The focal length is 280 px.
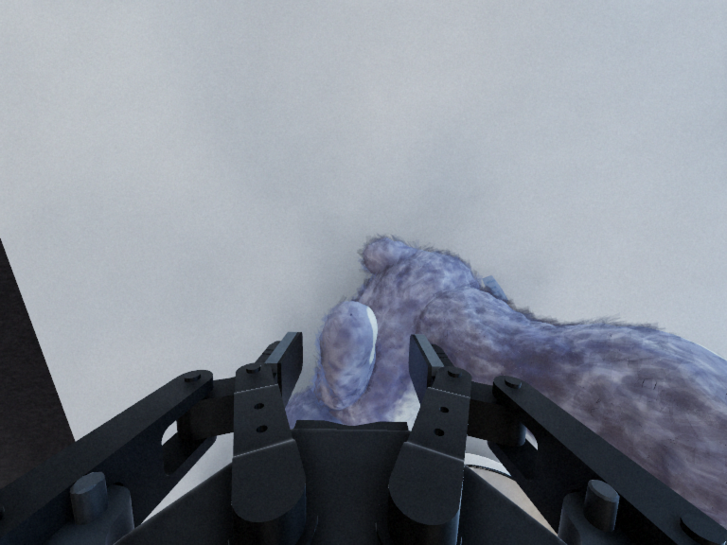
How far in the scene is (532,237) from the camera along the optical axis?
0.240 m

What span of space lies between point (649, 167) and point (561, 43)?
123 millimetres

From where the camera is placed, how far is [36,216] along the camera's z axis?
10.87 inches

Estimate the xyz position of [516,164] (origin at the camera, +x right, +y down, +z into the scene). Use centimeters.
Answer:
(12.9, -9.1, 23.2)

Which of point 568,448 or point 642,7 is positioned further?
point 642,7

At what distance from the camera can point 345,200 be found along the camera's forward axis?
249 millimetres

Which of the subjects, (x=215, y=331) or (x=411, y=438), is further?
(x=215, y=331)

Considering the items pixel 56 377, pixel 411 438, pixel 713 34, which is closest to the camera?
pixel 411 438

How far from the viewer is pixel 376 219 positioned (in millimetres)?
249

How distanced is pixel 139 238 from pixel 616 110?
43.6 centimetres

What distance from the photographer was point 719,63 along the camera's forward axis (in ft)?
0.688

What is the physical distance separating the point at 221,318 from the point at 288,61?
243mm

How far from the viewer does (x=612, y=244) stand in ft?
0.774

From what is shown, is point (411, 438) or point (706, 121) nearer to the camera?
point (411, 438)

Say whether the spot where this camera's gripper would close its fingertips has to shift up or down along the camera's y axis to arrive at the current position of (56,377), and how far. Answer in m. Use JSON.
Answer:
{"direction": "down", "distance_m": 0.075}

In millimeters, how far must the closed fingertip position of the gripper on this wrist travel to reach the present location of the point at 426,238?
141

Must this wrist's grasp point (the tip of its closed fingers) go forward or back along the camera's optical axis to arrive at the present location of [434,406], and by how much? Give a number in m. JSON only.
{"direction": "back", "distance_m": 0.070}

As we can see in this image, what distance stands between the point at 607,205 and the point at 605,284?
68mm

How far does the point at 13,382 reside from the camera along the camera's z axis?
4.048ft

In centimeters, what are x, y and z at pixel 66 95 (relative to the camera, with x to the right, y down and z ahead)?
(-27.4, -16.4, 25.4)

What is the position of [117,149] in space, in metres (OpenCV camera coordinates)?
(-0.231, -0.115, 0.259)

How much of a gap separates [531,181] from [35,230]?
47.7cm

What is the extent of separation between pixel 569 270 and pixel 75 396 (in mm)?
525

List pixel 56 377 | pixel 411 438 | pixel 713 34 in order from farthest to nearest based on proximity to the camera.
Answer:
1. pixel 56 377
2. pixel 713 34
3. pixel 411 438

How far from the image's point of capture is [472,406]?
0.094 meters

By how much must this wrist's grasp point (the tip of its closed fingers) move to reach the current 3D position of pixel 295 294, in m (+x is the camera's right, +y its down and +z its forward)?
(-0.062, -0.020, 0.123)

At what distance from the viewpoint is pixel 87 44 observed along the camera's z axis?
0.246m
